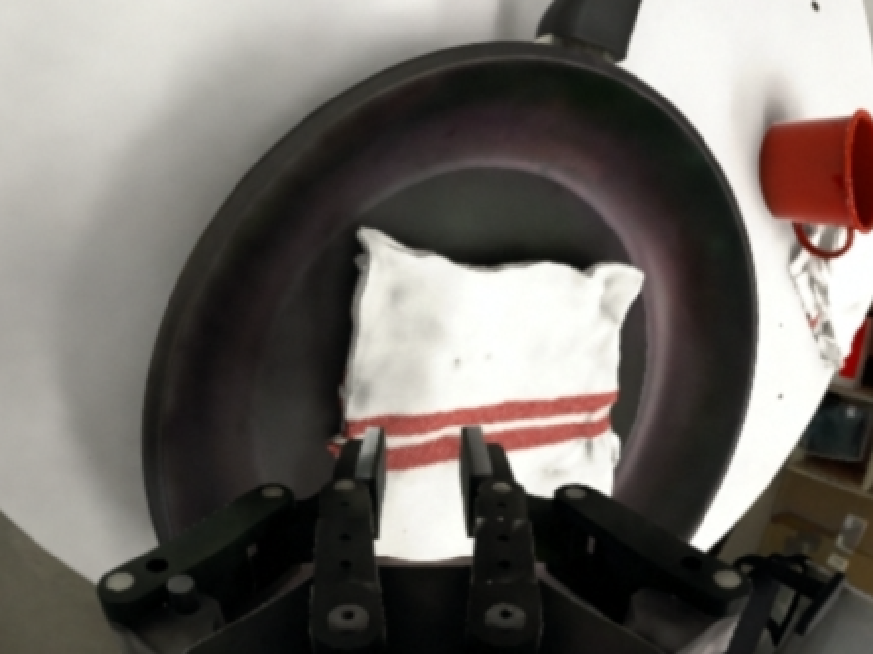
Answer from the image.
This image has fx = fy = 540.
Gripper needs to go left or right to reach the red mug?
That's right.

Is pixel (215,205) left or right of the robot hand?
It's left for pixel (215,205).

Along the direction of approach, how far does the red mug lie ahead of the tips? A rough figure will do.
14 centimetres in the pointing direction.

How far does the hand need to go straight ahead to be even with pixel (215,205)? A rough figure will do.
3 centimetres ahead.

how far is the red mug off the gripper line vertically in the hand cam
A rough figure will do.
You need 11 centimetres up.

How far is pixel (215,205) from the tool's pointing line, up or down, in the wrist camera image? A rough figure will do.
Approximately 8 centimetres up.

